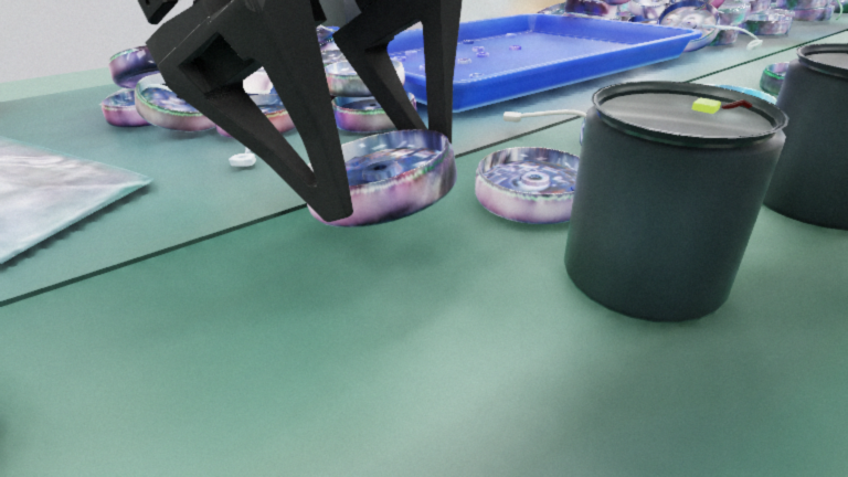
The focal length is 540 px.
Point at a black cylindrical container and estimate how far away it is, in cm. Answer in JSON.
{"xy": [672, 148], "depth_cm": 17.4}
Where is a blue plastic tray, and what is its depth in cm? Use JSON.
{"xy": [575, 57], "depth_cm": 45.5}
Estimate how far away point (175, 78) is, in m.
0.19
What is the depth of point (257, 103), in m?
0.43
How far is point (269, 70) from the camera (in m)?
0.16
